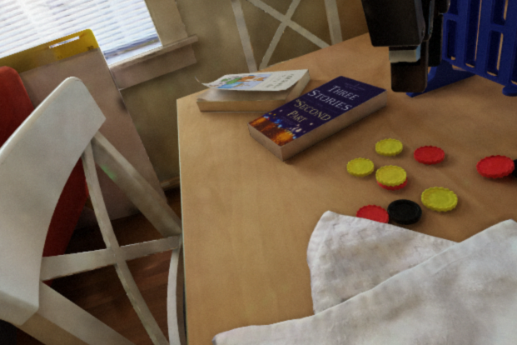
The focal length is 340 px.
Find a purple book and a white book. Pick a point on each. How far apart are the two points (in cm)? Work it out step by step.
Purple book: pixel (331, 109), depth ≈ 51.8 cm
White book: pixel (265, 95), depth ≈ 62.9 cm
Offset in the image plane ≈ 9.2 cm
Depth offset = 62.9 - 51.8 = 11.1 cm
Straight-line distance = √(offset in the image plane² + depth offset²) = √(9.2² + 11.1²) = 14.4 cm
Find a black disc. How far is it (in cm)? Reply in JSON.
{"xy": [399, 212], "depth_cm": 36.2}
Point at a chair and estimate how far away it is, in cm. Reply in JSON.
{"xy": [5, 264], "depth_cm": 30.9}
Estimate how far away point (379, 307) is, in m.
0.29
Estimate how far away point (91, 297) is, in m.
1.39
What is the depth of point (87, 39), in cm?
135.3
